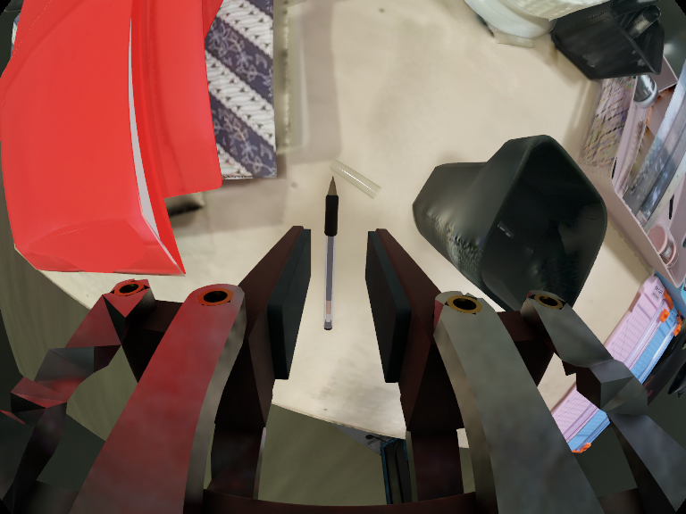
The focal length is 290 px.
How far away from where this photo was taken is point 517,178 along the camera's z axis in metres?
0.107

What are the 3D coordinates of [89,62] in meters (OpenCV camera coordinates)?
(-0.183, -0.141, 0.116)

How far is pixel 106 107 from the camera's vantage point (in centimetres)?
12.7

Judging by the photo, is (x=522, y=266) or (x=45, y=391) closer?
(x=45, y=391)

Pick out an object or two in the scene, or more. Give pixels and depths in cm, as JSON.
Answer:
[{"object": "black holder", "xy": [518, 196], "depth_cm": 15.6}, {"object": "red folder", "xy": [80, 161], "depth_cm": 14.4}, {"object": "ruler", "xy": [643, 194], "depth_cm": 21.7}, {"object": "pink paper trimmer", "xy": [652, 302], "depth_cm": 28.5}]

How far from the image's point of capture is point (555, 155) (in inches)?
4.27

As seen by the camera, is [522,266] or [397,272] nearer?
[397,272]

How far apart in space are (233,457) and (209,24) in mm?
226

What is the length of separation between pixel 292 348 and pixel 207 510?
50mm

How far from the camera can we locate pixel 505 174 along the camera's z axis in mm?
115

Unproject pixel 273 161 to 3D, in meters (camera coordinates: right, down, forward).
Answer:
(-0.048, -0.066, 0.189)

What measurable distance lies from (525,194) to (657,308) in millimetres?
484

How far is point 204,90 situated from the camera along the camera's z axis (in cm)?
14.2

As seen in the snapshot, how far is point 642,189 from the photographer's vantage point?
0.705 feet

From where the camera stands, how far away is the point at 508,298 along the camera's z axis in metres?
0.151

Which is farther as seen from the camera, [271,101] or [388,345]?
[271,101]

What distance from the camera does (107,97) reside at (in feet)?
0.408

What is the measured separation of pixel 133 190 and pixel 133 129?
47 millimetres
